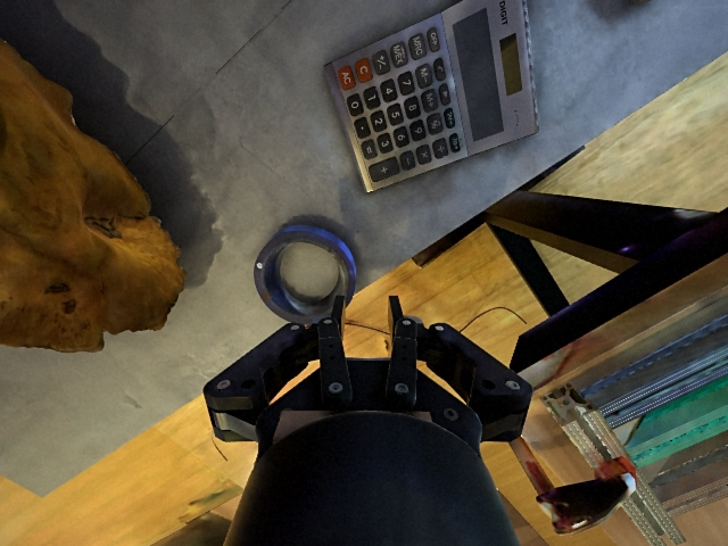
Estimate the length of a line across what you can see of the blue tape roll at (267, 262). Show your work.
Physical span ≈ 9.6 cm
Edges: (259, 295), (350, 251)
Span in the image = sqrt((350 - 259)^2 + (295 - 251)^2) = 101 px
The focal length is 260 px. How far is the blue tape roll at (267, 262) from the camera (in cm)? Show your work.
Distance = focal length * physical span / span in the image = 260 * 9.6 / 101 = 24.7 cm
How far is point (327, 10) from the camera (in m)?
0.197
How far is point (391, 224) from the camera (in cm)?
25.5
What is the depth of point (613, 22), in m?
0.200
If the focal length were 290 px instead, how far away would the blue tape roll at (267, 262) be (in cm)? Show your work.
Distance = focal length * physical span / span in the image = 290 * 9.6 / 101 = 27.6 cm
